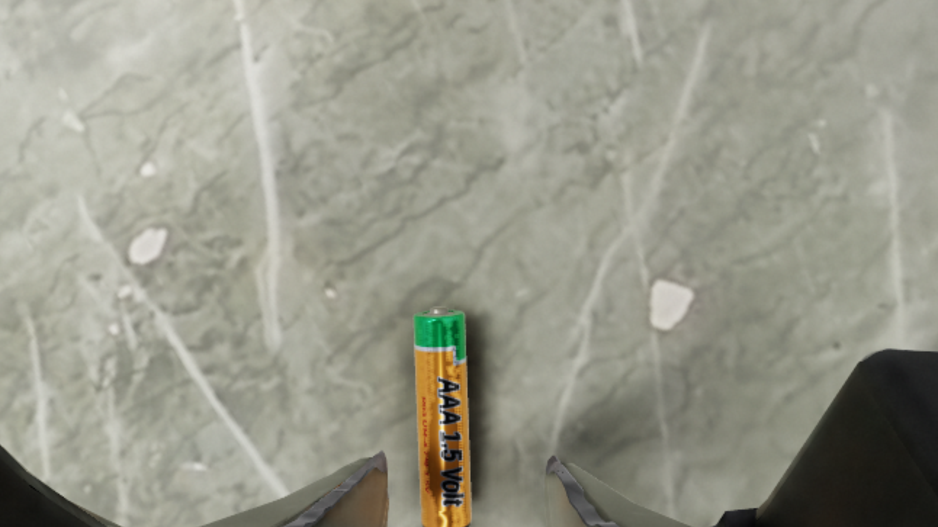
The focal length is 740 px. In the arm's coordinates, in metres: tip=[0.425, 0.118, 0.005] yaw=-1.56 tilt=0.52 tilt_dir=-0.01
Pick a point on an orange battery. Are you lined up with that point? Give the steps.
Orange battery: pixel (436, 383)
Spot straight below the gripper: (464, 429)
Gap right in the image ~ -0.006 m
Gap up in the image ~ 0.010 m
Image right, in the arm's axes = (cos(yaw), sin(yaw)) = (cos(-1.56), sin(-1.56)) = (0.011, -1.000)
Image up, in the arm's axes = (-sin(yaw), cos(yaw)) = (1.000, 0.011)
Move = gap right * image right + gap up * image up = -0.006 * (0.011, -1.000) + 0.010 * (1.000, 0.011) = (0.010, 0.006) m
Target = tip + move = (0.425, 0.118) + (0.010, 0.006) = (0.435, 0.124) m
Length of the move = sqrt(0.010**2 + 0.006**2) = 0.012 m
Lined up (within 0.02 m)? 0.012 < 0.02, so yes
